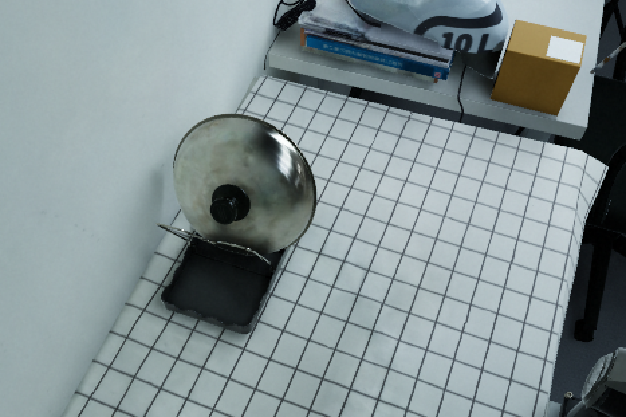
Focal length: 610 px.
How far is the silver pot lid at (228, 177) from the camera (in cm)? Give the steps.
Actual span ≈ 20.4 cm
Endpoints: (173, 162), (316, 202)
Apparent span = √((316 − 173)² + (202 − 162)²) = 148 px
Depth = focal length × actual span / apparent span = 610 × 20.4 / 148 = 84.1 cm
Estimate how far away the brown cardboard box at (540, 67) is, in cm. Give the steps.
Actual span ≈ 12.4 cm
Endpoints: (502, 58), (576, 76)
Apparent span = √((576 − 502)² + (76 − 58)²) = 76 px
Depth = focal length × actual span / apparent span = 610 × 12.4 / 76 = 99.5 cm
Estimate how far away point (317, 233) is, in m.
0.950
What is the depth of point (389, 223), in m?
0.964
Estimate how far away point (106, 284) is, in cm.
81.0
